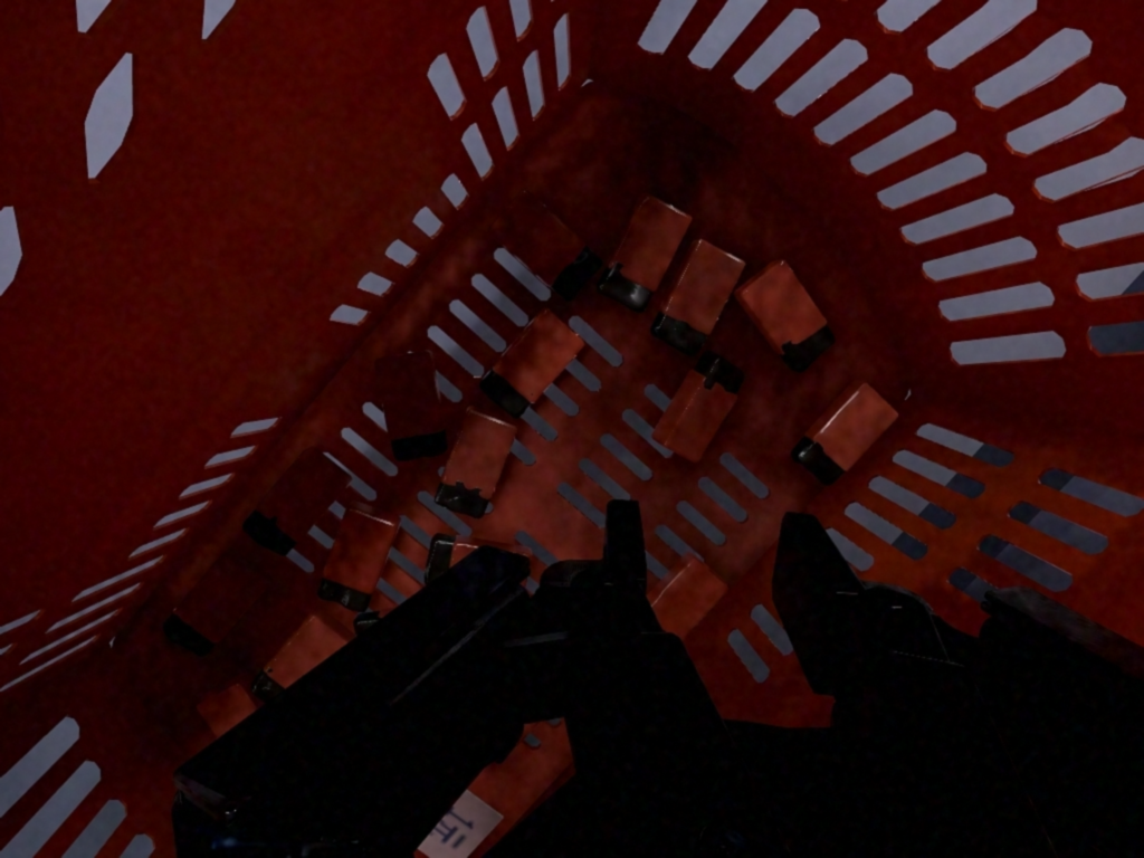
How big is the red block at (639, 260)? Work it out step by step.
Real size: about 4.2 cm
Edge pixels: (619, 301), (668, 203)
Apparent size = sqrt((668 - 619)^2 + (301 - 203)^2) = 110 px
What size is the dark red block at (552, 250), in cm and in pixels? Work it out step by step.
Real size: about 4.2 cm
Edge pixels: (504, 208), (586, 281)
Apparent size = sqrt((586 - 504)^2 + (281 - 208)^2) = 110 px
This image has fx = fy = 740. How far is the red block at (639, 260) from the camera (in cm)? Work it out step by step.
Distance = focal length * real size / apparent size = 740 * 4.2 / 110 = 28.3 cm
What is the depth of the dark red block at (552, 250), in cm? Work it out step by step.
Distance = focal length * real size / apparent size = 740 * 4.2 / 110 = 28.3 cm
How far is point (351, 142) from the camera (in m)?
0.18
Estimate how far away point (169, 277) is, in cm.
15.7
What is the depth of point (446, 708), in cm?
11.2
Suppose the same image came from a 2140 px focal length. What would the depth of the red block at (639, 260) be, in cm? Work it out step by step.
Distance = focal length * real size / apparent size = 2140 * 4.2 / 110 = 81.7 cm
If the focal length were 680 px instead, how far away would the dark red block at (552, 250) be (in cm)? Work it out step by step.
Distance = focal length * real size / apparent size = 680 * 4.2 / 110 = 26.0 cm
